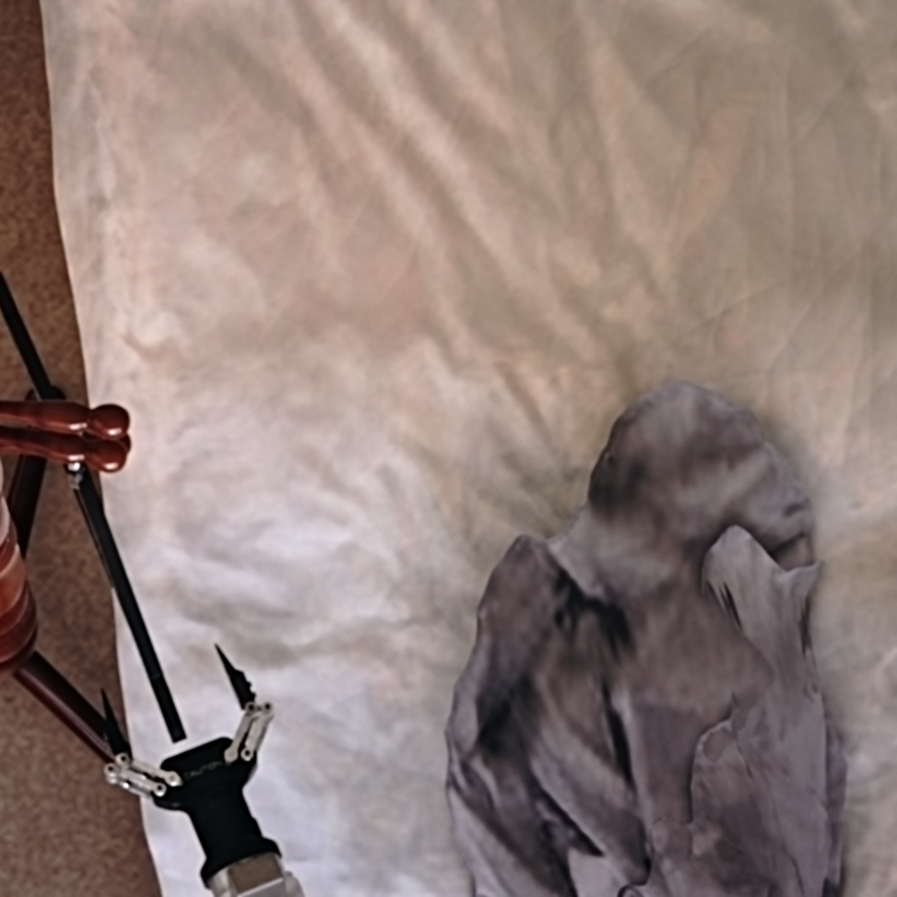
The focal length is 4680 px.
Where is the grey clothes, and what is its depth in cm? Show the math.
Pixel: (643, 649)
Opposite edges: (475, 637), (811, 637)
Size in the image = 811 − 475 = 336 px
True size ≈ 33.2 cm
Distance = focal length × true size / size in the image = 4680 × 33.2 / 336 = 462.4 cm
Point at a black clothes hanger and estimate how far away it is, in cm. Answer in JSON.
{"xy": [86, 494], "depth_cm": 387.6}
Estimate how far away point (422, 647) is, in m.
4.561
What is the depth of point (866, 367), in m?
4.611
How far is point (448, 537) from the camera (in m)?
4.578
